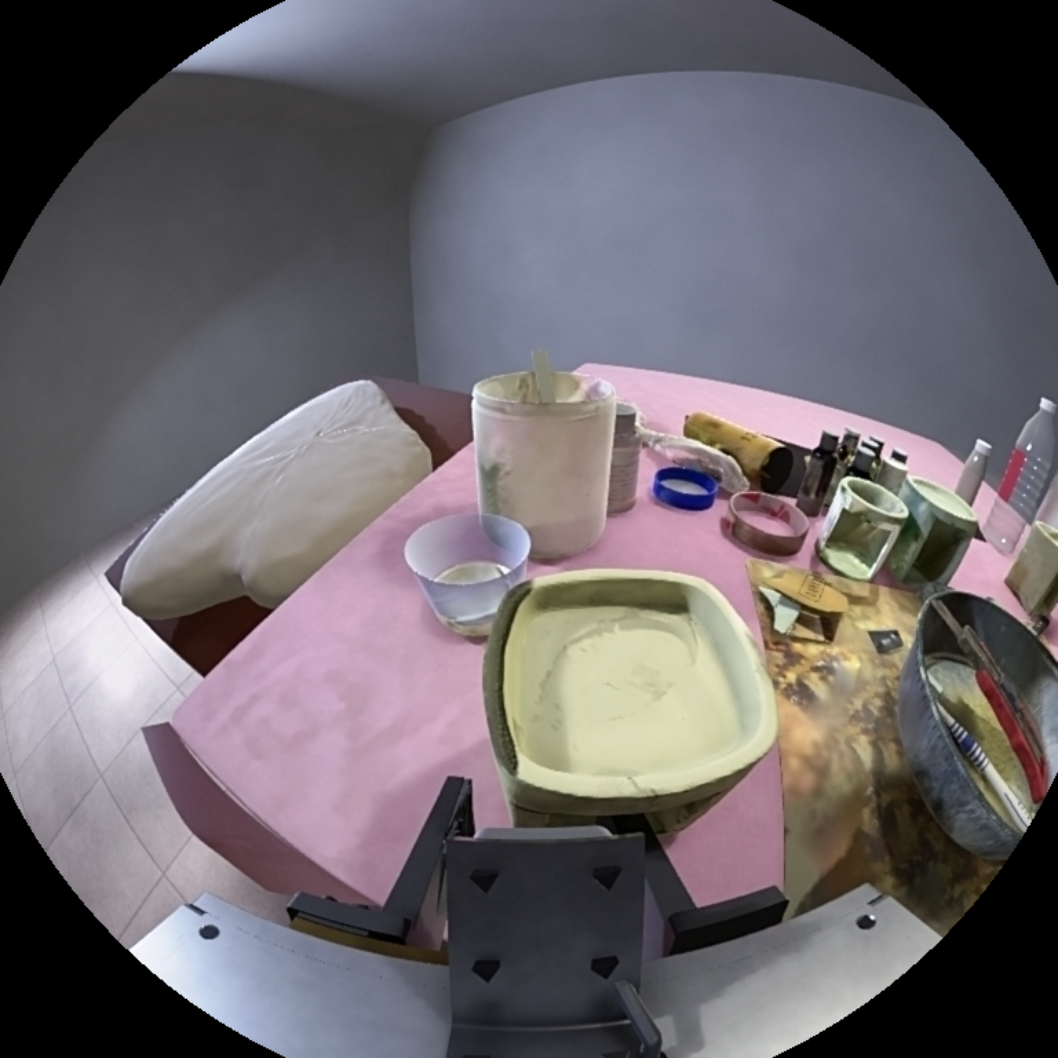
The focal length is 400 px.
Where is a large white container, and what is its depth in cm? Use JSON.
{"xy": [559, 444], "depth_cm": 26.3}
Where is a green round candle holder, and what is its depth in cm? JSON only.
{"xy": [868, 509], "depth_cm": 24.7}
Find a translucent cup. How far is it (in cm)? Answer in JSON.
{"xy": [462, 610], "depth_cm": 22.9}
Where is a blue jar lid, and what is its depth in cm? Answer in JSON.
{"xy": [697, 496], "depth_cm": 36.7}
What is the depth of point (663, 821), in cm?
13.5
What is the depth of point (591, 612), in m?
0.147
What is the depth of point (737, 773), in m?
0.082
